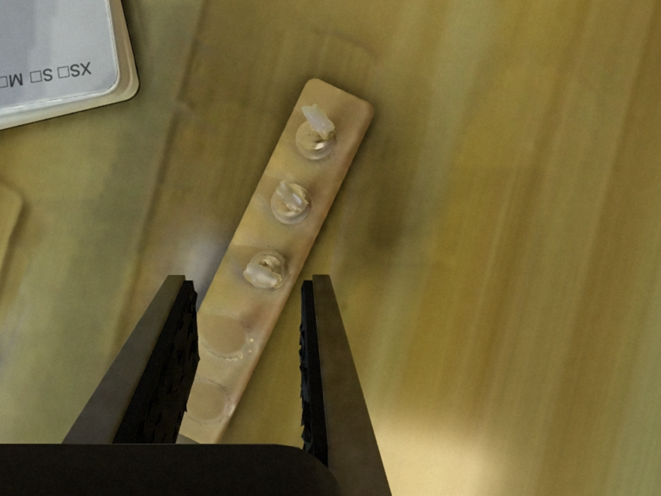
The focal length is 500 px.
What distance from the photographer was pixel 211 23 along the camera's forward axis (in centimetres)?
15.3

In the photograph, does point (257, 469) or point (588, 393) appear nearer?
point (257, 469)

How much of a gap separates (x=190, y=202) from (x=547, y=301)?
116 millimetres

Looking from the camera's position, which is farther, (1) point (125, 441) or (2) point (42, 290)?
(2) point (42, 290)

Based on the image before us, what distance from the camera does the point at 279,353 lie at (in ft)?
0.51

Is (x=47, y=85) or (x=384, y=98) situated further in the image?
(x=384, y=98)

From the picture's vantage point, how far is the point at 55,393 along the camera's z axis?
15.1cm

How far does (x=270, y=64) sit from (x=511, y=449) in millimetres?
142

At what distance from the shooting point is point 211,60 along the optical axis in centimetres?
15.3

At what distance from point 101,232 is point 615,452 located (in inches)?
6.86

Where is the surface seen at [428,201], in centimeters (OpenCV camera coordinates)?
(3.0, -1.5, 15.9)

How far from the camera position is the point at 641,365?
0.17 metres

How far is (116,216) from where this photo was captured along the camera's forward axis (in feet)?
0.50

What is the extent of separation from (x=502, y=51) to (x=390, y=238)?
6.9cm

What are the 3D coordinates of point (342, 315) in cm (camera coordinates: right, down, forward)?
(0.3, 2.1, 15.8)

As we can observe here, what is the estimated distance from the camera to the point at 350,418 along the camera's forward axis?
0.07 metres

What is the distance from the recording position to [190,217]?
0.15m
